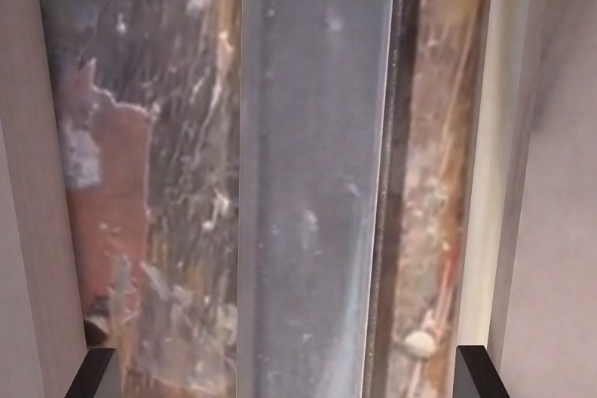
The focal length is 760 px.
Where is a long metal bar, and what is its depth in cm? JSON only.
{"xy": [301, 42], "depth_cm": 24.9}
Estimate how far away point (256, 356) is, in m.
0.287
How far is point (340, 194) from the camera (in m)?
0.266
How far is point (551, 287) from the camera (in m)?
0.214
